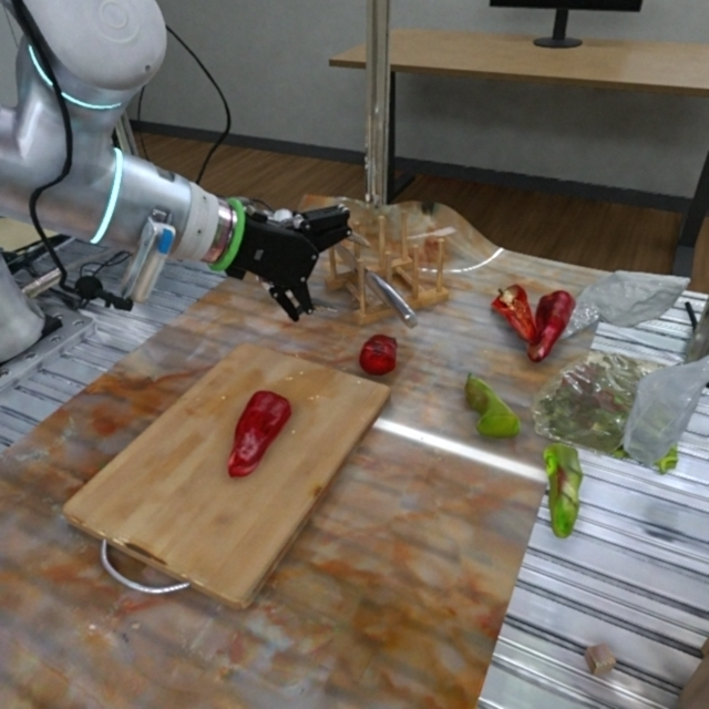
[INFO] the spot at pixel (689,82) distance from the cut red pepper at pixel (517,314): 64.2 inches
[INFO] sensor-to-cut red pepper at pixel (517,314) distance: 35.5 inches
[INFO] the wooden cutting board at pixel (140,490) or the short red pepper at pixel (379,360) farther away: the short red pepper
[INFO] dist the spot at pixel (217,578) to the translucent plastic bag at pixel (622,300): 25.8 inches
